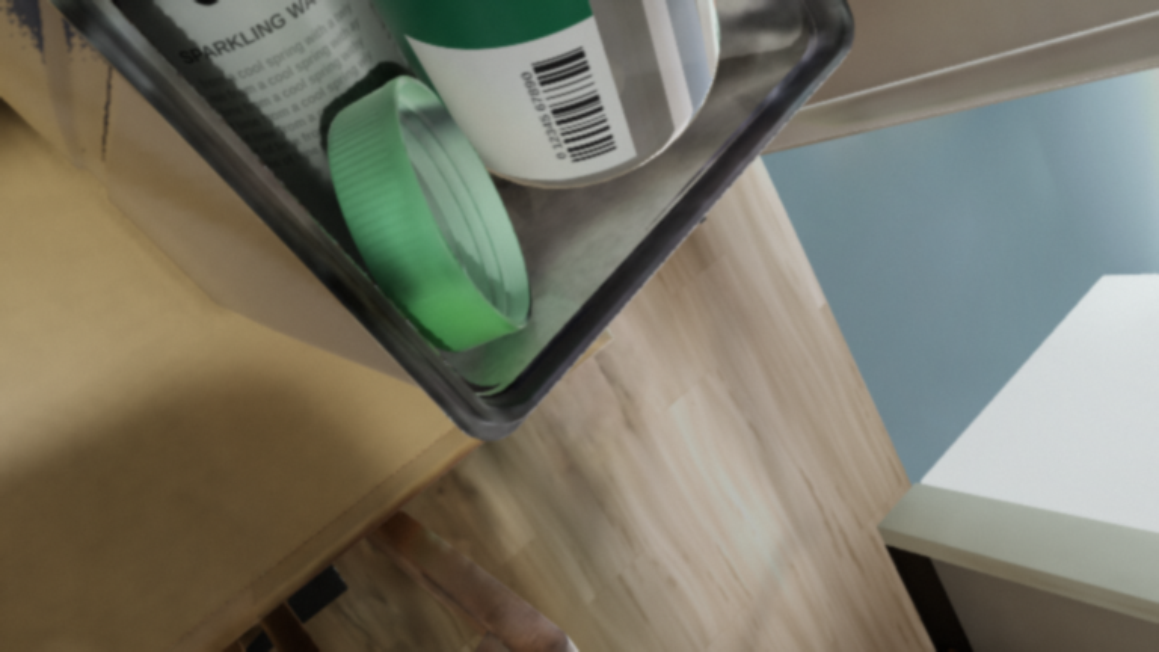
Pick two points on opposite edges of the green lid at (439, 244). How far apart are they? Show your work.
Physical size ≈ 5.7 cm
Endpoints: (365, 96), (488, 342)
Size in pixels = √((488 − 365)² + (342 − 96)²) = 275 px
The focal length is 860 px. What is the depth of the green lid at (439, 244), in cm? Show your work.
Distance = focal length × physical size / size in pixels = 860 × 5.7 / 275 = 17.8 cm
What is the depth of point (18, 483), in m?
0.43
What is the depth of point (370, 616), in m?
1.32
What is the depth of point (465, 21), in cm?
17.1
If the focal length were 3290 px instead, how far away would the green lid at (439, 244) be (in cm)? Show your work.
Distance = focal length × physical size / size in pixels = 3290 × 5.7 / 275 = 68.2 cm
